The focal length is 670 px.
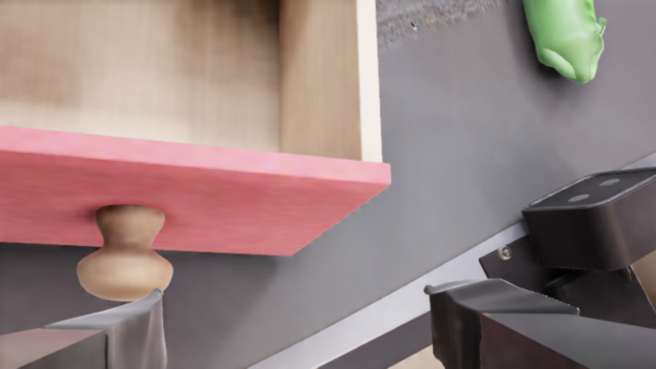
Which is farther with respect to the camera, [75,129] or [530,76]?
[530,76]

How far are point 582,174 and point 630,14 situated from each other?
4.07 inches

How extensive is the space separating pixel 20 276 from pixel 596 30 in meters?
0.254

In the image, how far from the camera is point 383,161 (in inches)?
10.80

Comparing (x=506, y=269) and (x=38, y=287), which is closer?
(x=38, y=287)

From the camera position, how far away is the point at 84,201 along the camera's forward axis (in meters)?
0.169

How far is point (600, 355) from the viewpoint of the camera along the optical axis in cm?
6.9

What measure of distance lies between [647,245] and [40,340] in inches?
8.75

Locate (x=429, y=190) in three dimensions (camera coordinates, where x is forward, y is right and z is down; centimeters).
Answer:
(27.7, 4.2, 0.2)

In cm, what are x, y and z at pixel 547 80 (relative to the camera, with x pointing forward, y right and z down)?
(31.7, 10.4, -4.9)

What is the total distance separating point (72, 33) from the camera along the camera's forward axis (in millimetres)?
234

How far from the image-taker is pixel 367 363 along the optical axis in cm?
24.8

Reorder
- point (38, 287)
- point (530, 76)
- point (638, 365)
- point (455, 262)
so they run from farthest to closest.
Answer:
point (530, 76), point (455, 262), point (38, 287), point (638, 365)

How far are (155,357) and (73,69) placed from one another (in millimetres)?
143

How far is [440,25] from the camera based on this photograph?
30.6cm

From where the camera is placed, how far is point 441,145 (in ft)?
0.938

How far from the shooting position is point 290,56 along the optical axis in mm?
241
